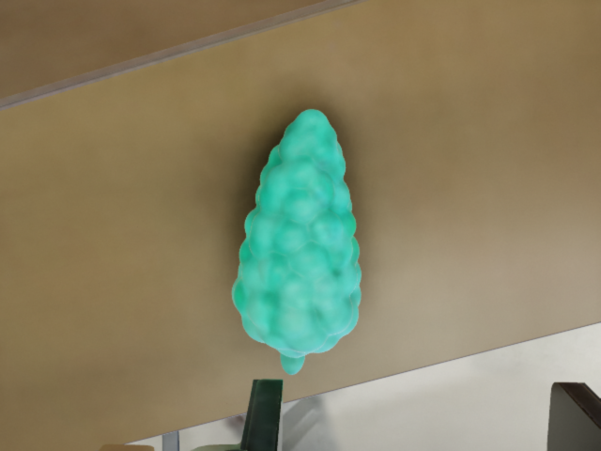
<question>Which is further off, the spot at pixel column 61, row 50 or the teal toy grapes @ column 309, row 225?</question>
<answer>spot at pixel column 61, row 50</answer>
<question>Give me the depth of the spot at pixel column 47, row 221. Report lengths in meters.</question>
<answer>0.221</answer>
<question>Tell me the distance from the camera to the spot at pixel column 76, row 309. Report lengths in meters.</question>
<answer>0.238</answer>
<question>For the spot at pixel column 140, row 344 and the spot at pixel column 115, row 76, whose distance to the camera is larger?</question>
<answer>spot at pixel column 140, row 344</answer>
